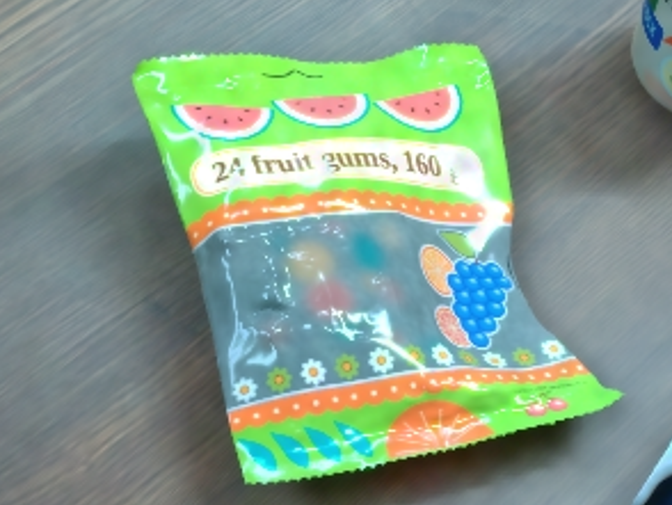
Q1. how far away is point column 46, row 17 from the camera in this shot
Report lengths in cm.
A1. roughly 81.6 cm

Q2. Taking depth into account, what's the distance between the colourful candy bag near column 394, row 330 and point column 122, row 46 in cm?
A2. roughly 17.9 cm

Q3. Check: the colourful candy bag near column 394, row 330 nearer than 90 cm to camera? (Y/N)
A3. Y

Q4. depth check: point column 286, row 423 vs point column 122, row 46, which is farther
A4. point column 122, row 46

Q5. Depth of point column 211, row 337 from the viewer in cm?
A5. roughly 73.7 cm

